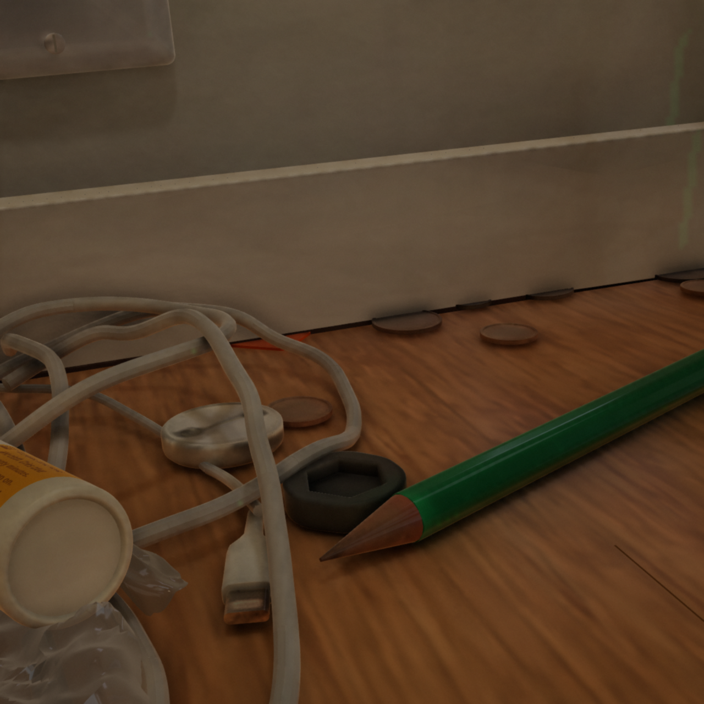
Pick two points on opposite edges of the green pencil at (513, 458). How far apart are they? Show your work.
Actual size ≈ 1.1 cm
Endpoints: (505, 441), (526, 484)
Size in the image = √((526 − 505)² + (484 − 441)²) = 48 px
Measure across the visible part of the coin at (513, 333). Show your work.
Actual size ≈ 1.9 cm
Endpoints: (479, 333), (537, 333)
Size in the image = 537 − 479 = 58 px
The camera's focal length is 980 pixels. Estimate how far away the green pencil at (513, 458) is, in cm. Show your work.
Depth = focal length × actual size ÷ size in the image = 980 × 1.1 ÷ 48 = 22.5 cm
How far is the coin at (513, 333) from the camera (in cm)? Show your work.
Depth = focal length × actual size ÷ size in the image = 980 × 1.9 ÷ 58 = 32.1 cm
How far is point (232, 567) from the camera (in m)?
0.188
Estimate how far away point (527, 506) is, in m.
0.217
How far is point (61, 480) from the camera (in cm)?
15.1
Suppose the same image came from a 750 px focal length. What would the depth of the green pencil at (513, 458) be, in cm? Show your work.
Depth = focal length × actual size ÷ size in the image = 750 × 1.1 ÷ 48 = 17.2 cm
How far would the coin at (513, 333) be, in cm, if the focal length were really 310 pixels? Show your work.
Depth = focal length × actual size ÷ size in the image = 310 × 1.9 ÷ 58 = 10.2 cm
